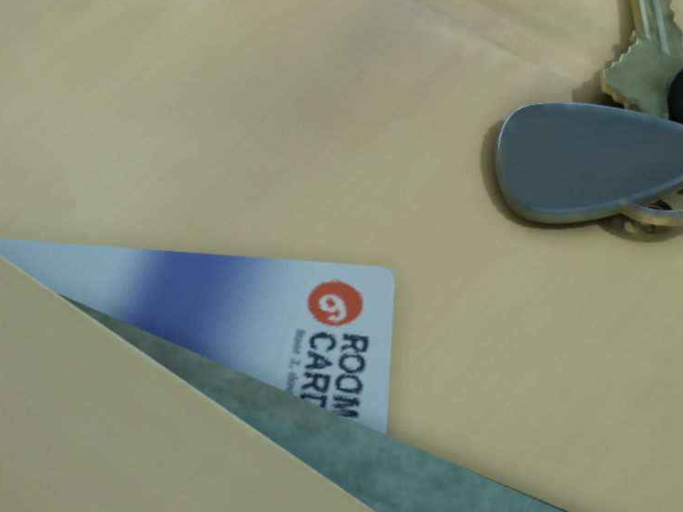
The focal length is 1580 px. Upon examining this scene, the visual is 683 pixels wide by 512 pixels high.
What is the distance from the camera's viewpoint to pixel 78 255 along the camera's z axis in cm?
27.2

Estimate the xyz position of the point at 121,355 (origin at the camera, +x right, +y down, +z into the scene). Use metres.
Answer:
(-0.031, 0.014, 0.220)

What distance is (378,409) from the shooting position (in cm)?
25.6

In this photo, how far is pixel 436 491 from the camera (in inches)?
9.62

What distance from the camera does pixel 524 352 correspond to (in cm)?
26.6

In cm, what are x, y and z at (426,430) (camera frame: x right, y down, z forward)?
(1.4, 2.8, 25.7)

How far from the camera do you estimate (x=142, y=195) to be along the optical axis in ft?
0.931

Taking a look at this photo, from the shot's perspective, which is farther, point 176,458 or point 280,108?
point 280,108

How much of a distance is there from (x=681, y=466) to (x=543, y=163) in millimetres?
62

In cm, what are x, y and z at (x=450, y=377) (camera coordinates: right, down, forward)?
(1.8, 2.0, 26.3)

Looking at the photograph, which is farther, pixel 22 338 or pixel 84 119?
pixel 84 119

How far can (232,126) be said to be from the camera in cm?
29.4

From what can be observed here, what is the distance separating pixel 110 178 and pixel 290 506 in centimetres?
9.8

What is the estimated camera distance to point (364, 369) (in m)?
0.261

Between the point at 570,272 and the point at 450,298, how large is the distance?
0.022m

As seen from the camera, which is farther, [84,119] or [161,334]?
[84,119]

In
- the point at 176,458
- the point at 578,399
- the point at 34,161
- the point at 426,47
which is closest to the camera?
the point at 176,458

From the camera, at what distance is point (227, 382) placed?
254 mm

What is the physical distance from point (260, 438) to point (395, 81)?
109mm

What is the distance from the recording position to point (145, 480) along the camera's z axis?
20.8 centimetres

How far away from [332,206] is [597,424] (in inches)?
2.44

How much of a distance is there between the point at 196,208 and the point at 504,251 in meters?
0.055

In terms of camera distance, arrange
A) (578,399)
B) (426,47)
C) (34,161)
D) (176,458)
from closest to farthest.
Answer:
(176,458) < (578,399) < (34,161) < (426,47)
